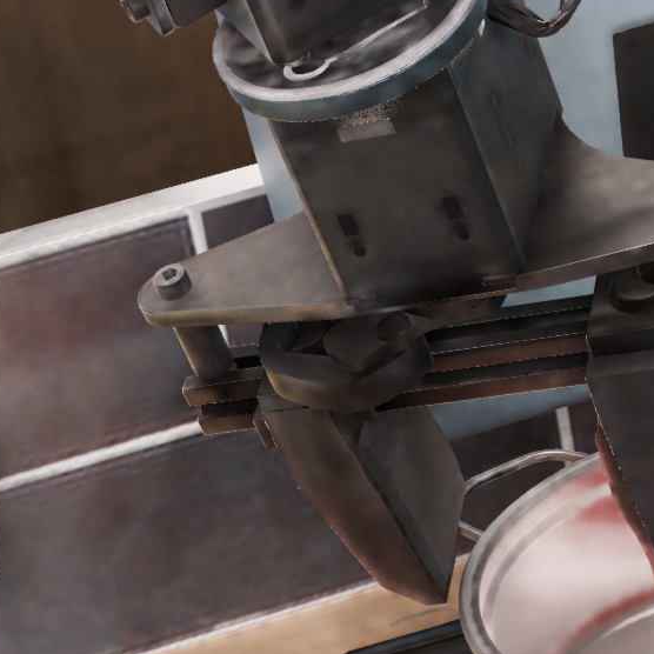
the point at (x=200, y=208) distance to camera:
54 cm
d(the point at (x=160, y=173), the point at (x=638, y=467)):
28 cm
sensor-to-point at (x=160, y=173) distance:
69 cm
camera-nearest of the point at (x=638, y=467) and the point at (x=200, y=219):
the point at (x=638, y=467)
